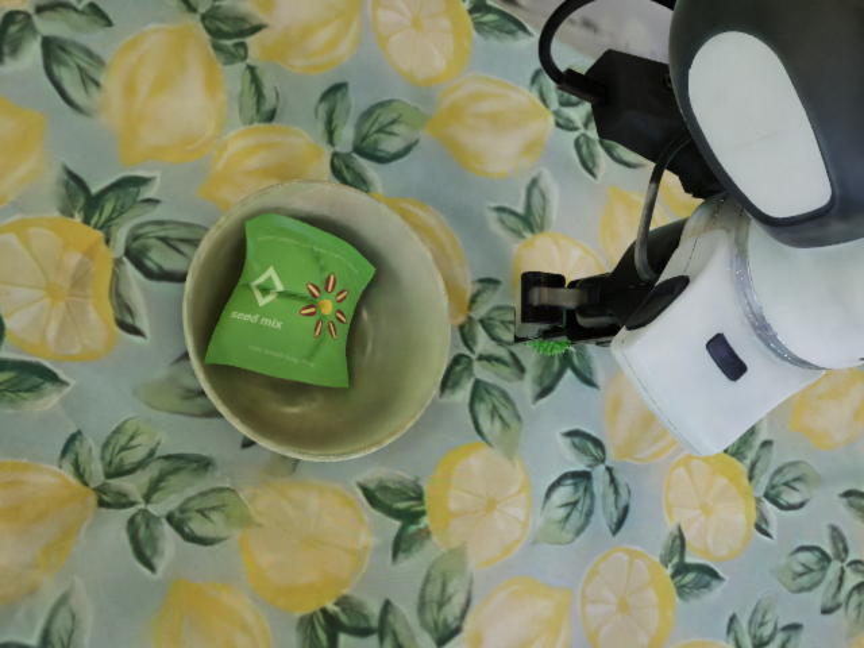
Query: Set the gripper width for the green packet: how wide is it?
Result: approx. 67 millimetres
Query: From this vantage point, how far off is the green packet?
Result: approx. 527 millimetres
